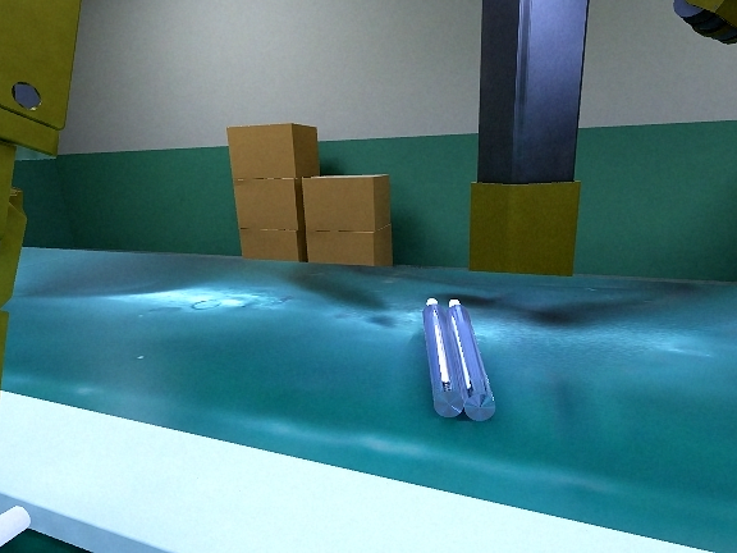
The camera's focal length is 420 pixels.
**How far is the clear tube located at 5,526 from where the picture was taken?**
0.130 m

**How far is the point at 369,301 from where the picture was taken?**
0.347 m

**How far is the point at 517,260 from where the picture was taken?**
0.680 m

